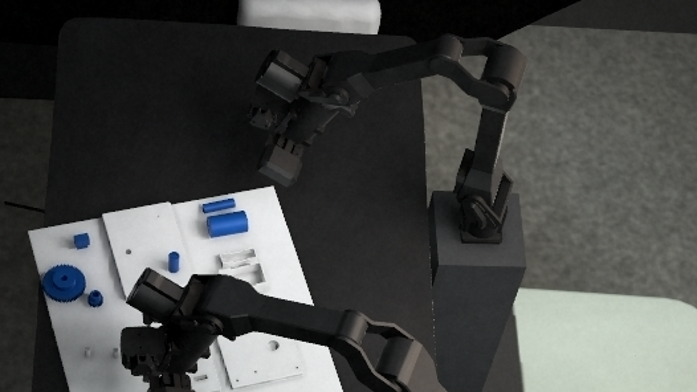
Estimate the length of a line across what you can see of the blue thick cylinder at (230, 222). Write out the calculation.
True size ≈ 6.1 cm
Endpoints: (207, 227), (247, 220)
Size in pixels = √((247 - 207)² + (227 - 220)²) = 41 px
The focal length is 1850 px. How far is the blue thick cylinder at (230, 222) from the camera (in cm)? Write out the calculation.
Distance = focal length · true size / size in pixels = 1850 · 6.1 / 41 = 275.2 cm
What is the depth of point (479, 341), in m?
3.10
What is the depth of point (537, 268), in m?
3.93
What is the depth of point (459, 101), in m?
4.12
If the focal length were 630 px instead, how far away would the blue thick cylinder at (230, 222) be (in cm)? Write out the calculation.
Distance = focal length · true size / size in pixels = 630 · 6.1 / 41 = 93.7 cm
